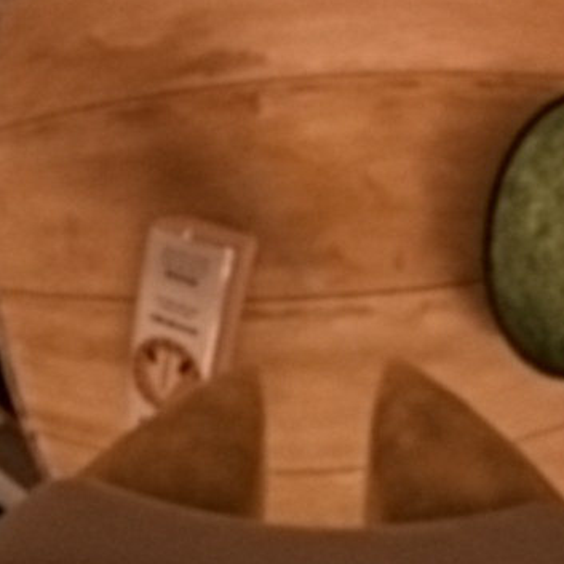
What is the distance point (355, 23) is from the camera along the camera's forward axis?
0.207 metres

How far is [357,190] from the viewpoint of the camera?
232mm

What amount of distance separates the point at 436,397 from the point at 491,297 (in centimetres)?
13.8

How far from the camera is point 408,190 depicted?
22.8cm

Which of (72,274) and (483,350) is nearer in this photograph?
(483,350)

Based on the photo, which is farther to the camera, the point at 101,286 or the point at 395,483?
the point at 101,286

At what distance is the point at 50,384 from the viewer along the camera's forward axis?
304 millimetres

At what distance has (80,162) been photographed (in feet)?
0.838

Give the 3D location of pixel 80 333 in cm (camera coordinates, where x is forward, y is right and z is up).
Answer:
(28.5, -17.0, -5.1)

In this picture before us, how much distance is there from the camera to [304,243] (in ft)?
0.801

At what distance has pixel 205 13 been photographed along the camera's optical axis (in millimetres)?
219

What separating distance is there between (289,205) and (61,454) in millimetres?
354

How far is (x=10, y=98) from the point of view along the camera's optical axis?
0.837 ft

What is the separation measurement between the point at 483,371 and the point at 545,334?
0.055 m

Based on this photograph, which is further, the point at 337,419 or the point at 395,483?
the point at 337,419

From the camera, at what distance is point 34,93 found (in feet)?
0.822

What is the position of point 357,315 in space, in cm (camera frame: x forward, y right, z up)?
(25.0, 5.0, -2.4)

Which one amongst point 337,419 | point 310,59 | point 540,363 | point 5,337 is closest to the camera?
point 540,363

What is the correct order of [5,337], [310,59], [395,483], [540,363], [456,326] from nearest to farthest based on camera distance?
1. [395,483]
2. [540,363]
3. [310,59]
4. [456,326]
5. [5,337]

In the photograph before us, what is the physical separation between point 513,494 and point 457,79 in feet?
0.832

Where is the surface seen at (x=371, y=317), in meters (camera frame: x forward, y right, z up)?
(0.249, 0.060, -0.025)

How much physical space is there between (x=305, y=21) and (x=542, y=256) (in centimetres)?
24.2

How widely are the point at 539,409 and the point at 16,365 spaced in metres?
0.479
